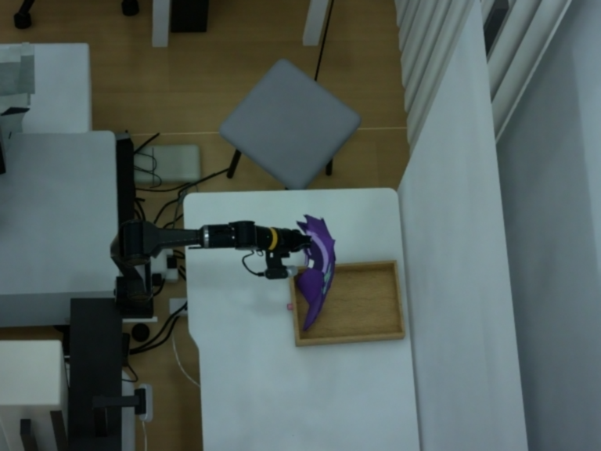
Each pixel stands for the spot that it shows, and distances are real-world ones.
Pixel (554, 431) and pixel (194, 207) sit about 1.20 meters from each other.
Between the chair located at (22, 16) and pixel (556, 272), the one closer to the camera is pixel (556, 272).
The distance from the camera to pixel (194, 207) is 4.69 meters.
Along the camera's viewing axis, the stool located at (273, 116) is 5.12 meters out.
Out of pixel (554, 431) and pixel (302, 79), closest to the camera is pixel (554, 431).
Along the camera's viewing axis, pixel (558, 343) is 4.04 meters out.
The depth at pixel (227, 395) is 4.52 meters.
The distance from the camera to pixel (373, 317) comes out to 4.62 meters.
